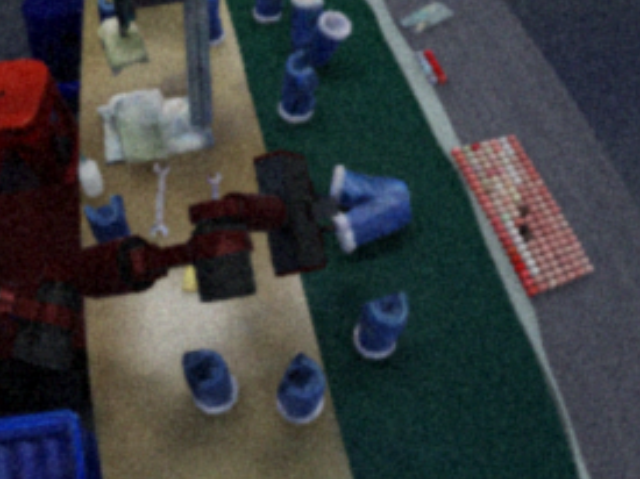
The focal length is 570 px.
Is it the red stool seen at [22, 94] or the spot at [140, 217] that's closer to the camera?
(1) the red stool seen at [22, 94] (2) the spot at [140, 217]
(2)

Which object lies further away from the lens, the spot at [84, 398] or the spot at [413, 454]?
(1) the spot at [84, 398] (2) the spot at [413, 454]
(1)

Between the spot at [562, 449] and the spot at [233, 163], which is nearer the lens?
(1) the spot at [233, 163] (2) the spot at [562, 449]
(2)

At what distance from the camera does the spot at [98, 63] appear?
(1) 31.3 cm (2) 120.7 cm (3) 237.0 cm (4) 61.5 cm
(2)

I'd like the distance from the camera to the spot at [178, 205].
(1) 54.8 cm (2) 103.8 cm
(2)

